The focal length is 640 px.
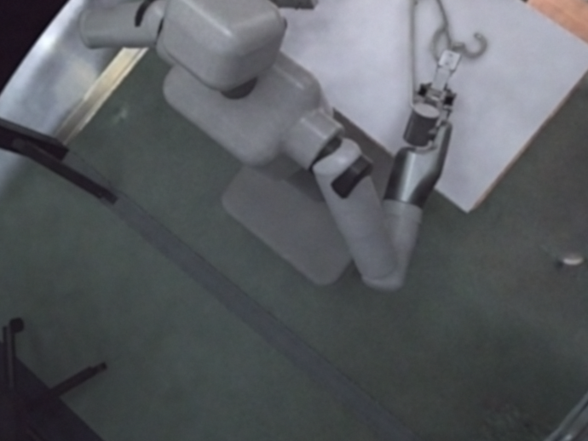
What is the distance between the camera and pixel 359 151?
1.087 meters

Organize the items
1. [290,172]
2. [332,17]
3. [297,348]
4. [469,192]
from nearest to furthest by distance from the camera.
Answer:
1. [290,172]
2. [469,192]
3. [332,17]
4. [297,348]

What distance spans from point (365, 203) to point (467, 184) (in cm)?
52.2

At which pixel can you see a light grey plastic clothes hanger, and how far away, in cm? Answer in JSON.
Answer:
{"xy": [453, 45], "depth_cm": 157.4}

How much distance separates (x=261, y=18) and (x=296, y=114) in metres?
0.207

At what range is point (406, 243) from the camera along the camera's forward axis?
4.197 feet

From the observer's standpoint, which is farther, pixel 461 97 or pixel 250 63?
pixel 461 97

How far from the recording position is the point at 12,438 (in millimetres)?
1892

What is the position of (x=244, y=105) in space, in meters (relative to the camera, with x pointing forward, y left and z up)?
(1.088, 0.085, 0.198)

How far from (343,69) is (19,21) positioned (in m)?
1.436

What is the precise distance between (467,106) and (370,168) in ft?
1.951

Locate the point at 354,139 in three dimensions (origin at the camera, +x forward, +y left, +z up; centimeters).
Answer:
(201.3, -19.4, 25.9)

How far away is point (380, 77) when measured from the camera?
1.620 meters

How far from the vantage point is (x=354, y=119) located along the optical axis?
5.328ft

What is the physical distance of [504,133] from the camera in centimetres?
154.3

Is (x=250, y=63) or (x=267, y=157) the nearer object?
(x=250, y=63)

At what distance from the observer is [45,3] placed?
8.007 ft

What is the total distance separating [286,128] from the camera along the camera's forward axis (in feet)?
3.556
